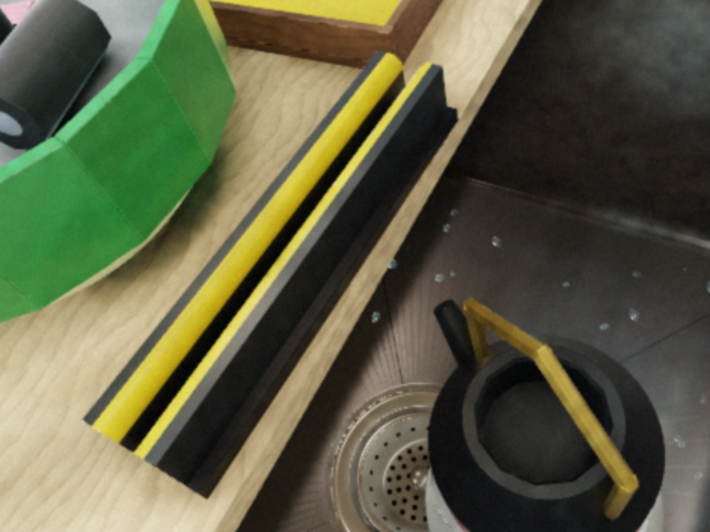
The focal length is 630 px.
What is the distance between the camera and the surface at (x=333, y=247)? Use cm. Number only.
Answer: 19.0
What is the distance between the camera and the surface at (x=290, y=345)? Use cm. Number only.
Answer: 18.4
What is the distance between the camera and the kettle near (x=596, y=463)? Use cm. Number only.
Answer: 23.6
